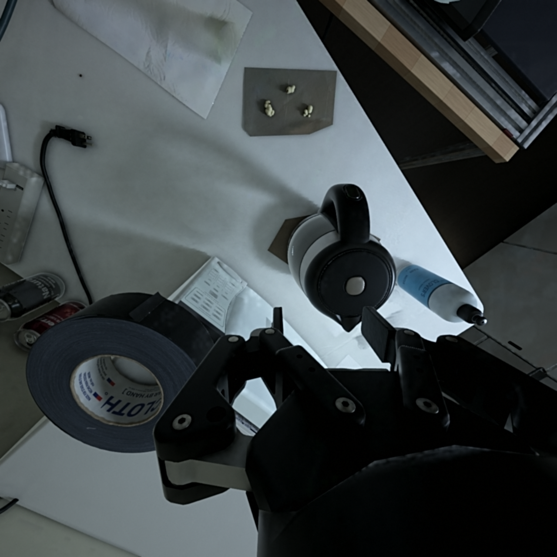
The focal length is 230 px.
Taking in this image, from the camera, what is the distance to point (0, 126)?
41.6 cm

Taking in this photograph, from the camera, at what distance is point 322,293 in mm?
317

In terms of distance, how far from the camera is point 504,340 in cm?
90.5

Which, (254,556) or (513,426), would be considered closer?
(513,426)

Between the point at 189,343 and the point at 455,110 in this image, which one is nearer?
the point at 189,343

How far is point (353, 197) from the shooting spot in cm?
29.6

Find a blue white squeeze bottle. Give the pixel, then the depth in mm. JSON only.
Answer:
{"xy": [447, 303], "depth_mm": 387}

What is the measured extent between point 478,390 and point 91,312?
25.2cm

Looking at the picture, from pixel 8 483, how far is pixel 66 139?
55.0 cm

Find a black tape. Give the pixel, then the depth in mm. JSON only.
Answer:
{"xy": [116, 414], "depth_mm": 221}

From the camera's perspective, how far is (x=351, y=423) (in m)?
0.065

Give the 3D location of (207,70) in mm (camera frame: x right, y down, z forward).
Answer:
(-125, -365, 401)

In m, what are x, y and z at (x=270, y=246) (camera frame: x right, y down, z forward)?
(-0.017, -0.072, 0.515)

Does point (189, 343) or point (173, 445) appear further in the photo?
point (189, 343)

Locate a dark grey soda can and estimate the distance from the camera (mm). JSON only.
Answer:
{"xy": [28, 291], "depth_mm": 457}

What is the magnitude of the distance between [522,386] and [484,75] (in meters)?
0.634

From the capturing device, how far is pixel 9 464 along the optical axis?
306mm

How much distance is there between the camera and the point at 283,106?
423 mm

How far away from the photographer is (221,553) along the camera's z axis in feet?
1.312

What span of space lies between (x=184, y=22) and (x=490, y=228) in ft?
5.237

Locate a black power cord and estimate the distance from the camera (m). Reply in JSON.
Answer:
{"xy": [78, 135], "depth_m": 0.417}

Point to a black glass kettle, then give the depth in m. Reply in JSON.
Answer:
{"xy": [328, 243], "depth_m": 0.316}
